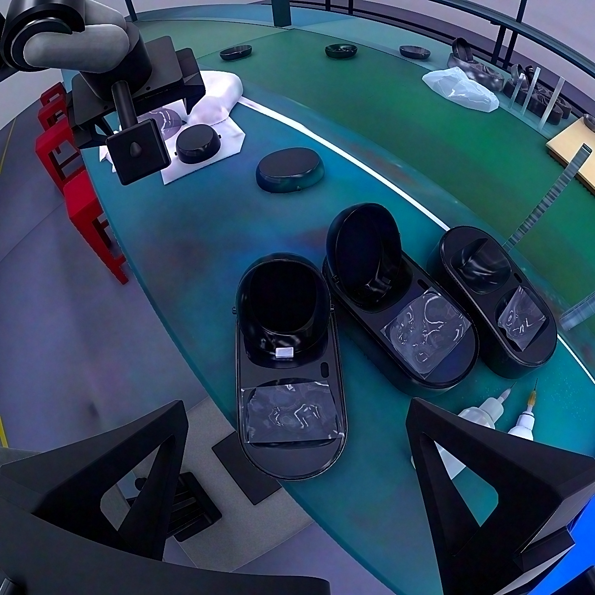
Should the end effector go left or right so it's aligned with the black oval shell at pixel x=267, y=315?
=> left
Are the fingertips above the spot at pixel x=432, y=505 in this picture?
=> yep
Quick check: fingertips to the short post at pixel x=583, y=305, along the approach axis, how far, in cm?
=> approx. 12.2 cm
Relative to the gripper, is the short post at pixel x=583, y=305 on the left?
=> nope
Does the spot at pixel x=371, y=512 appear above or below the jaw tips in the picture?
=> below
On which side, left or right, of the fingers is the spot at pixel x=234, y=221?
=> left
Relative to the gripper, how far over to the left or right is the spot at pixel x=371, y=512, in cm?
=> 6.6 cm right
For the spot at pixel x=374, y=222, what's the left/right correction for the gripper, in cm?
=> 7.5 cm right
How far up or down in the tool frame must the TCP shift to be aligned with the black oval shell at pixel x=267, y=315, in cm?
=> 2.3 cm down
